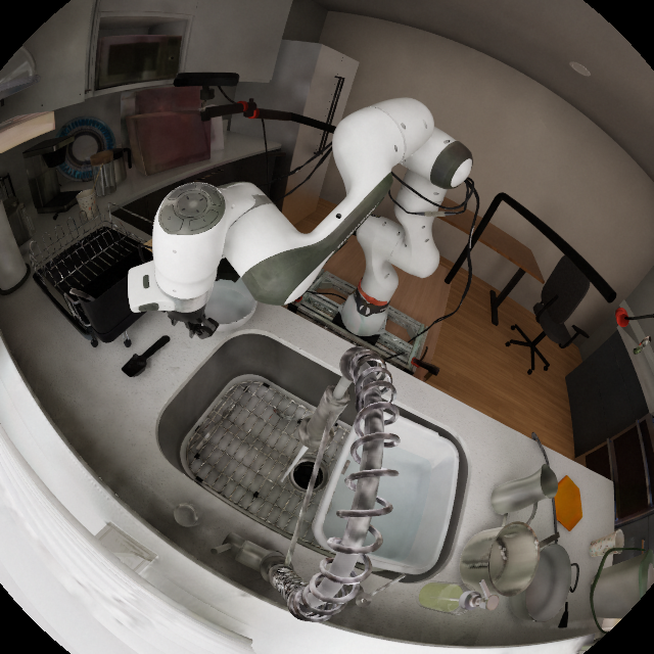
The distance separating the black scoop located at 137,366 and the black dish drying rack located at 76,261 is roughly 18.6 inches.
The segment joining the metal sink grid located at 246,389 and the dull red container located at 174,132 has a length of 53.5 inches.
The coffee maker located at 39,187 and the tap spout located at 325,413 sit about 60.8 inches from each other.
Looking through the camera, the dull red container located at 174,132 is about 43.5 inches away.
